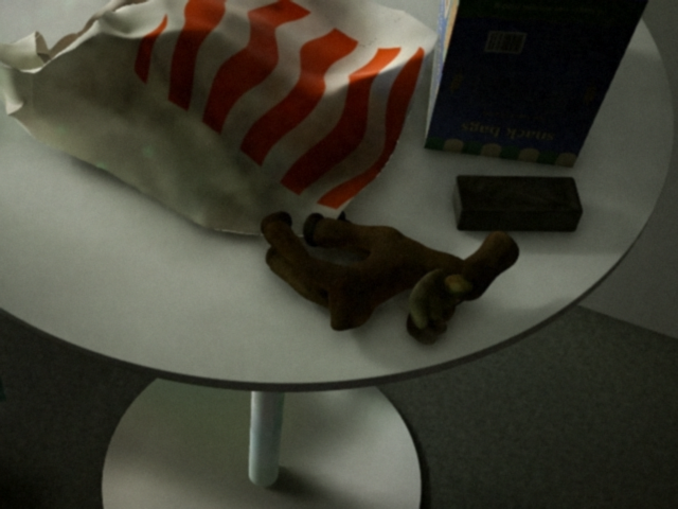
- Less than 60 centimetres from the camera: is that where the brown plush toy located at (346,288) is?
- No
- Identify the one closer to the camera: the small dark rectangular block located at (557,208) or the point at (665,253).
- The small dark rectangular block located at (557,208) and the point at (665,253) differ in depth, and the closer of them is the small dark rectangular block located at (557,208).
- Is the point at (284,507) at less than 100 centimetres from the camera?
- No
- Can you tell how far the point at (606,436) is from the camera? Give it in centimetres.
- The camera is separated from the point at (606,436) by 217.6 centimetres.
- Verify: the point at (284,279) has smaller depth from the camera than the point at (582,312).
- Yes
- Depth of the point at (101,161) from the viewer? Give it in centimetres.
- Measured from the camera, the point at (101,161) is 106.5 centimetres away.
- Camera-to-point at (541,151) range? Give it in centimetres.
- By my estimate, the point at (541,151) is 112.2 centimetres from the camera.
